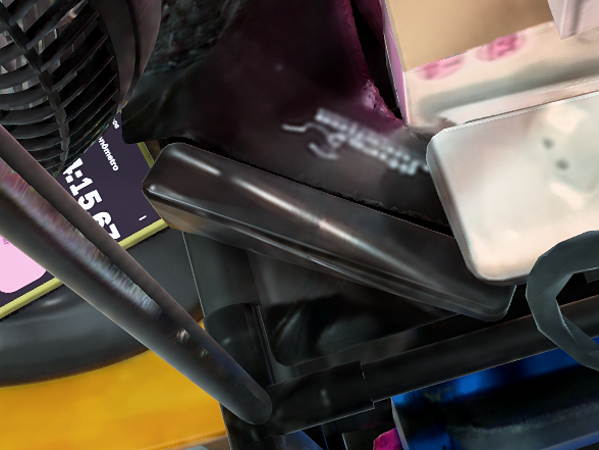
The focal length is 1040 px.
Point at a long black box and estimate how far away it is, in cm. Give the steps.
Location: (284, 211)
Opposite edges: (146, 174), (510, 302)
Apparent size = √((510 − 146)² + (302 − 174)²) = 386 px
Actual size ≈ 14.4 cm
Depth = focal length × actual size / apparent size = 1040 × 14.4 / 386 = 38.8 cm
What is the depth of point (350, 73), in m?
0.41
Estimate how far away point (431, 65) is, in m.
0.36
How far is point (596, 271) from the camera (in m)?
0.40
